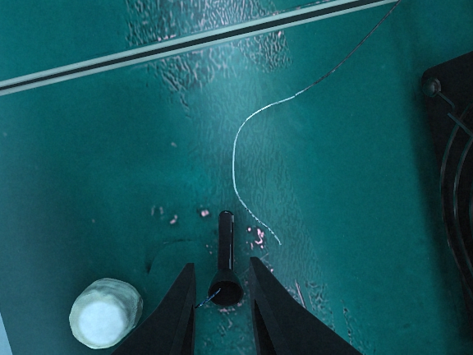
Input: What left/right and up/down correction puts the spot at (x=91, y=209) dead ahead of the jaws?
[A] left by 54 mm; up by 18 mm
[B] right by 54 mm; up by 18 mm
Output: [A] left by 54 mm; up by 18 mm
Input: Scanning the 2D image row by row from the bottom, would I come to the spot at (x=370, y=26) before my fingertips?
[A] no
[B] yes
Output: [A] no
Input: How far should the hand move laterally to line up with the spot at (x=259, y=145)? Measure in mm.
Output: right by 15 mm
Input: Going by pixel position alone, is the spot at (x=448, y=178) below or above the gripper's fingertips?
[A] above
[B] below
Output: [A] above
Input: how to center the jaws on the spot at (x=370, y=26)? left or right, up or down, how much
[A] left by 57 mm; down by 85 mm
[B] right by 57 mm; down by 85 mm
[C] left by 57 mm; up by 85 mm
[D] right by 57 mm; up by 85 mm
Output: [D] right by 57 mm; up by 85 mm
